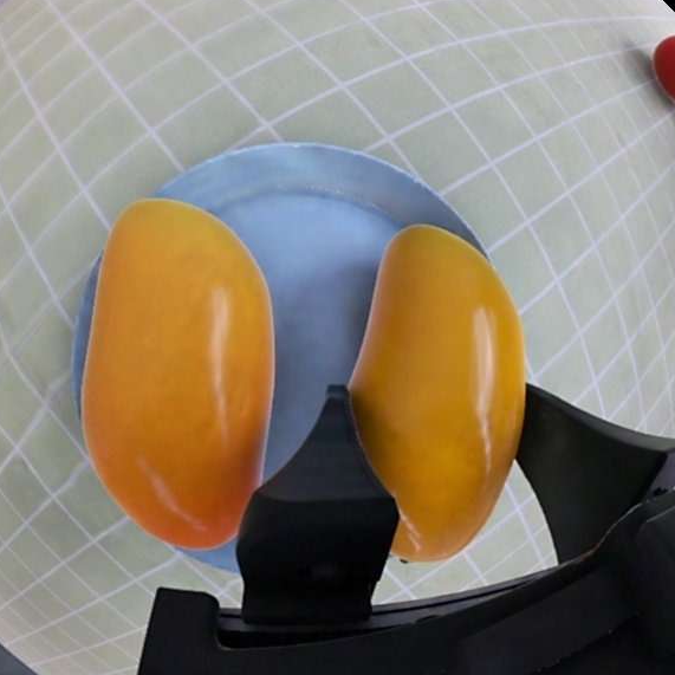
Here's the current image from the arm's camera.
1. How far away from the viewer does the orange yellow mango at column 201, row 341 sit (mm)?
83 mm
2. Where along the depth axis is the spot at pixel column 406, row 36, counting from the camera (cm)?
15.7 cm
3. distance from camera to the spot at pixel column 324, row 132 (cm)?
15.7 cm
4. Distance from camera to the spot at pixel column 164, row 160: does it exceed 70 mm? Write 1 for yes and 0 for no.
1
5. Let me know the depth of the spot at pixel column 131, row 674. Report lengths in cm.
17.0 cm
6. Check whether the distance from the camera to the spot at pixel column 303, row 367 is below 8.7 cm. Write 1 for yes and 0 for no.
0
